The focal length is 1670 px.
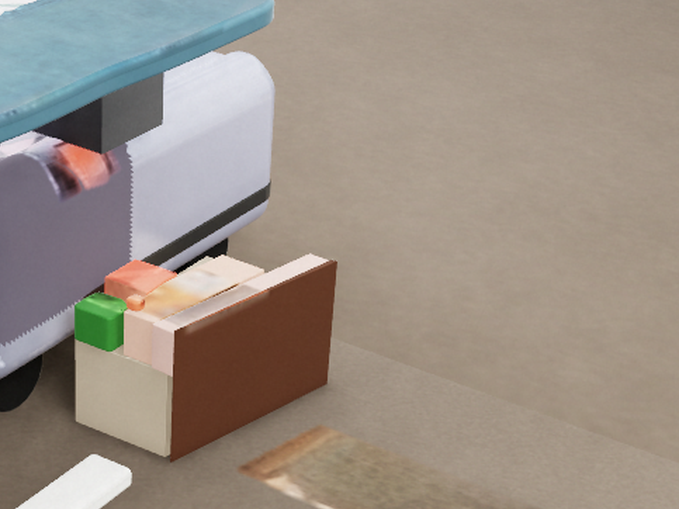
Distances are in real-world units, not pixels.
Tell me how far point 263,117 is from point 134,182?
341 millimetres

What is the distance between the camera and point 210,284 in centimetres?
238.8

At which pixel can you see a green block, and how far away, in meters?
[94,328], 2.331 meters

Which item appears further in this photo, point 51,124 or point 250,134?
point 250,134

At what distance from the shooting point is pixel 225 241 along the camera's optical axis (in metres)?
2.831

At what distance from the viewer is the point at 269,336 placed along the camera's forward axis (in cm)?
241.7

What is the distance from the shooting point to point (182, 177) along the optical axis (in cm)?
254.8

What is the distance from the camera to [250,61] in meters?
2.684

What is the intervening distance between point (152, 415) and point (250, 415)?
0.558ft

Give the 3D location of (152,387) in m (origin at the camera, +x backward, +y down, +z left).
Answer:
(-2.325, 0.184, 0.258)

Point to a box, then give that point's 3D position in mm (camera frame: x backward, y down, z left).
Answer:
(176,293), at (-2359, 55, 228)

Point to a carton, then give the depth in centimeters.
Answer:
(180, 398), 231.7 centimeters

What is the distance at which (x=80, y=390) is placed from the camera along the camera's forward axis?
2399 millimetres

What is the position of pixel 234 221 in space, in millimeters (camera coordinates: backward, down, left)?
(-2725, -53, 171)

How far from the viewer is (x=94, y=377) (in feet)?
7.794

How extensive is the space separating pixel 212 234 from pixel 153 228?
0.175 meters

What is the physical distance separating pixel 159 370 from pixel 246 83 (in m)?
0.565

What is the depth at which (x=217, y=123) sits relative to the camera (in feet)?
8.498
